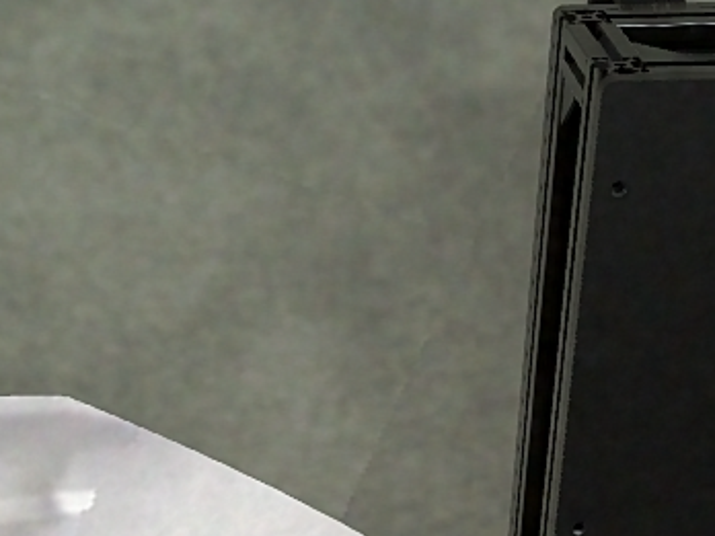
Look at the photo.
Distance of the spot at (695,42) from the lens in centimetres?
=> 85.7
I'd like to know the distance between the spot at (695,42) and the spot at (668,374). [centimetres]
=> 19.6
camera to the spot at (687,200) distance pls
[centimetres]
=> 78.4
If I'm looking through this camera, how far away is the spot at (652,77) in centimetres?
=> 75.7
